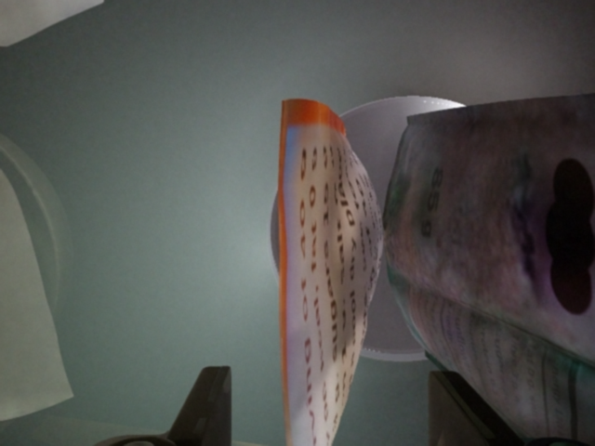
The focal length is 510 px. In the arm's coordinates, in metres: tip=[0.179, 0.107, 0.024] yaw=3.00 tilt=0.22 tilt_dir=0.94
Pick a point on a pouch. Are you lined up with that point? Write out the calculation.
Pouch: pixel (315, 178)
Going straight down, the gripper lands at: (335, 326)
Gap right in the picture ≈ -0.006 m
Gap up in the picture ≈ 0.048 m
Picture right, in the arm's axes = (cos(yaw), sin(yaw)) = (cos(3.00), sin(3.00)) = (-0.990, 0.141)
Picture up, in the arm's axes = (-sin(yaw), cos(yaw)) = (-0.141, -0.990)
Move = gap right × picture right + gap up × picture up = -0.006 × (-0.990, 0.141) + 0.048 × (-0.141, -0.990) = (-0.001, -0.048) m
Goal = tip + move = (0.179, 0.107) + (-0.001, -0.048) = (0.178, 0.059) m
Distance to move = √((-0.001)² + (-0.048)²) = 0.048 m
Lined up (within 0.02 m)? 0.048 ≥ 0.02, so no
